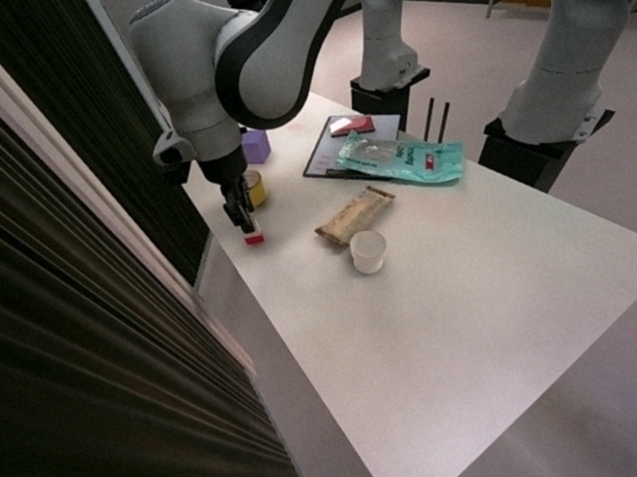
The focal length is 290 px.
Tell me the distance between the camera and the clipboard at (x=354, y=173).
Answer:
~68.6 cm
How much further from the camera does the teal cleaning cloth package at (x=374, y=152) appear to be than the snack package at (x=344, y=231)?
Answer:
~15.2 cm
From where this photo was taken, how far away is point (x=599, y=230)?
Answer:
~51.5 cm
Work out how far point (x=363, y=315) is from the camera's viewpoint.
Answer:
~46.5 cm
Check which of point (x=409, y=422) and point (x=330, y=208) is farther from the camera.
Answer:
point (x=330, y=208)
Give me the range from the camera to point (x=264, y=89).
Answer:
~28.0 cm
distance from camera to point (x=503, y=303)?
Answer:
~45.2 cm
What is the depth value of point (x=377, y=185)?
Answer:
~66.4 cm
